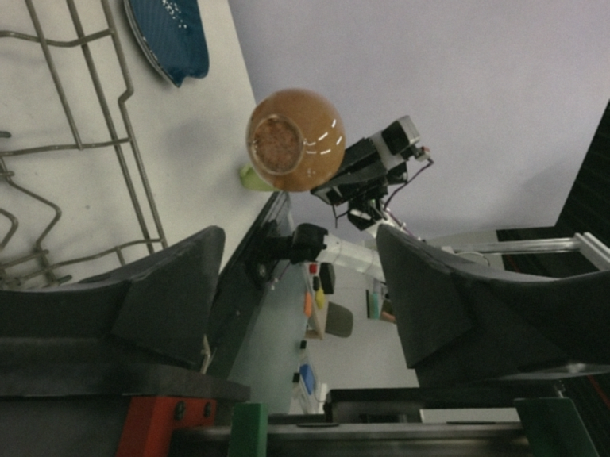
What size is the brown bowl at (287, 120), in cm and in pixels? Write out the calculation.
Physical size ≈ 12.1 cm
Opposite edges: (295, 87), (295, 192)
Size in the image = 192 - 87 = 105 px
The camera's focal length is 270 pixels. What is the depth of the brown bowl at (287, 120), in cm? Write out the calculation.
Distance from the camera = focal length · physical size / size in the image = 270 · 12.1 / 105 = 31.1 cm
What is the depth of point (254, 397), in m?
0.611
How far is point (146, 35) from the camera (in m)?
0.376
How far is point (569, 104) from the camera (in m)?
0.666
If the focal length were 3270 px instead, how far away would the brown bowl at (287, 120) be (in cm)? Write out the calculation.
Distance from the camera = focal length · physical size / size in the image = 3270 · 12.1 / 105 = 376.8 cm
